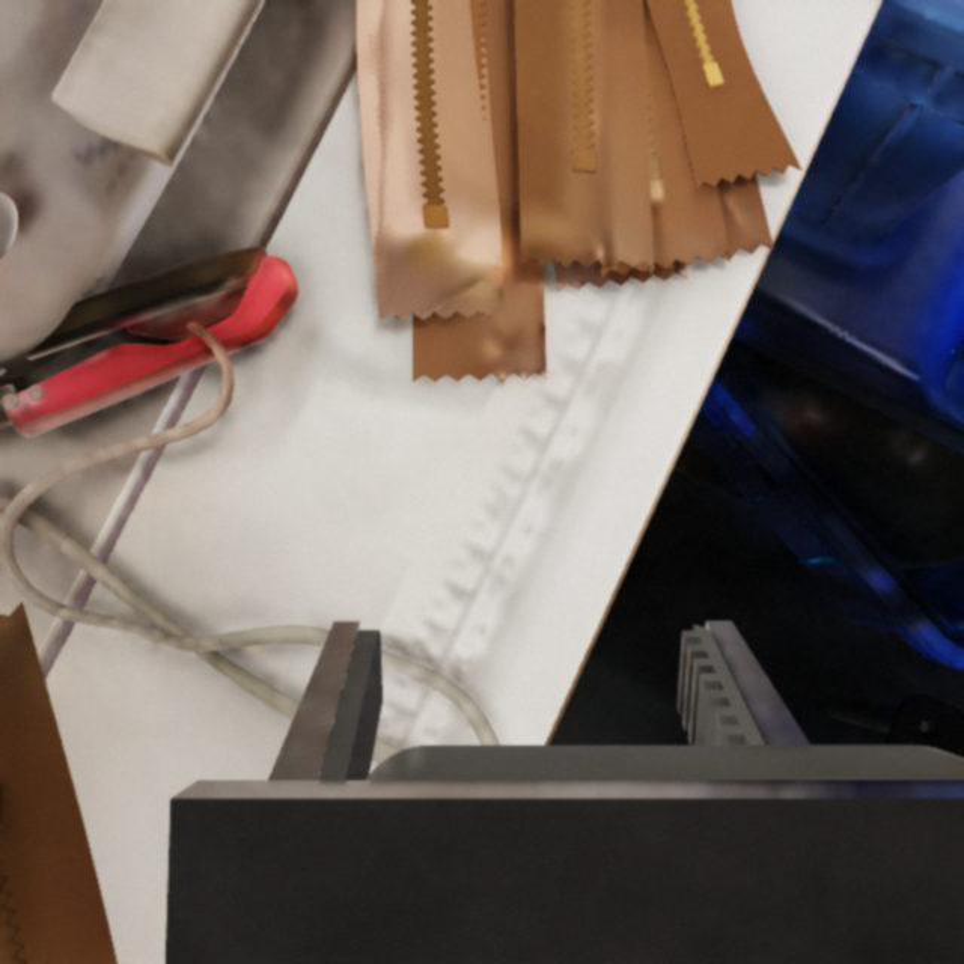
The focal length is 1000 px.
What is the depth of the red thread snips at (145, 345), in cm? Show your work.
True size ≈ 2.5 cm
Endpoints: (120, 284), (160, 383)
Apparent size = sqrt((160 - 120)^2 + (383 - 284)^2) = 107 px
Distance = focal length * true size / apparent size = 1000 * 2.5 / 107 = 23.4 cm
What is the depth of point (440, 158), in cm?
23.7
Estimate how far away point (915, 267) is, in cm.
51.3
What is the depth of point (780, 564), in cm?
98.4
